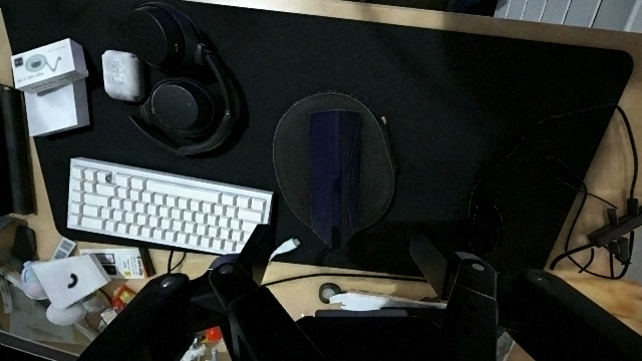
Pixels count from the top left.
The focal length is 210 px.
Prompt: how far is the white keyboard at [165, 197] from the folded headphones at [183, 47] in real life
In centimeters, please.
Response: 22.1 cm.

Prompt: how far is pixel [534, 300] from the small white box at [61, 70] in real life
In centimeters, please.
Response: 51.6 cm.

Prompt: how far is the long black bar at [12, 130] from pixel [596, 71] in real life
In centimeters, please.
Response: 88.1 cm.

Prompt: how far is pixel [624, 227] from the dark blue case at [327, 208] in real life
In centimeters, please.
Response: 50.6 cm.

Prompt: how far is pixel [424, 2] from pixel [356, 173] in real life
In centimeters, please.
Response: 107.3 cm.

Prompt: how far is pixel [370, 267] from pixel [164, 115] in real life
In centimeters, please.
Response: 40.8 cm.

